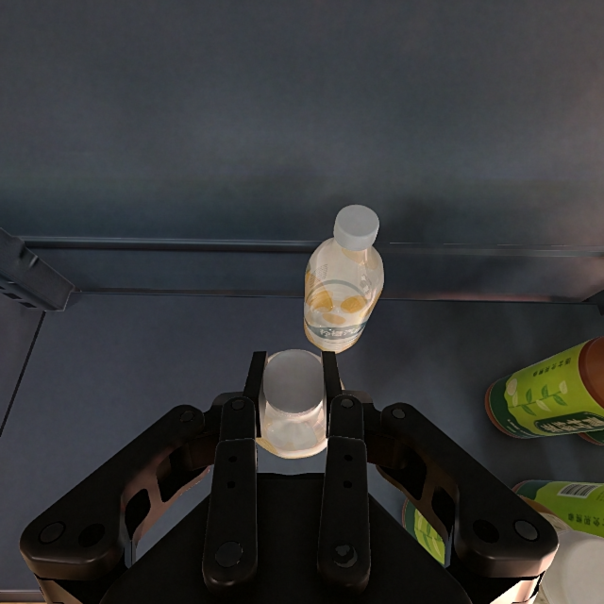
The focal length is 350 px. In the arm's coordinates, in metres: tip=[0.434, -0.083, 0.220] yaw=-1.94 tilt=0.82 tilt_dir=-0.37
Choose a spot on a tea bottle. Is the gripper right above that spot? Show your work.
Tea bottle: at (531, 403)
Where the gripper would land: (297, 412)
Gap right in the picture ≈ 0.204 m
Gap up in the picture ≈ 0.001 m
Picture right, in the arm's axes = (cos(yaw), sin(yaw)) = (cos(-1.94), sin(-1.94)) = (-0.361, -0.933)
Picture up, in the arm's axes = (-sin(yaw), cos(yaw)) = (0.933, -0.361)
Move = gap right · picture right + gap up · picture up = 0.204 · (-0.361, -0.933) + 0.001 · (0.933, -0.361) = (-0.073, -0.191) m
Target = tip + move = (0.434, -0.083) + (-0.073, -0.191) = (0.361, -0.274) m
Distance to move = √((-0.073)² + (-0.191)²) = 0.204 m
Lined up (within 0.02 m)? 0.204 ≥ 0.02, so no
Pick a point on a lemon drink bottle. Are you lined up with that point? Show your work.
Lemon drink bottle: at (343, 268)
Where the gripper would land: (297, 412)
Gap right in the picture ≈ 0.035 m
Gap up in the picture ≈ 0.087 m
Picture right, in the arm's axes = (cos(yaw), sin(yaw)) = (cos(-1.94), sin(-1.94)) = (-0.361, -0.933)
Picture up, in the arm's axes = (-sin(yaw), cos(yaw)) = (0.933, -0.361)
Move = gap right · picture right + gap up · picture up = 0.035 · (-0.361, -0.933) + 0.087 · (0.933, -0.361) = (0.069, -0.064) m
Target = tip + move = (0.434, -0.083) + (0.069, -0.064) = (0.503, -0.147) m
Distance to move = √(0.069² + (-0.064)²) = 0.094 m
Lined up (within 0.02 m)? 0.094 ≥ 0.02, so no
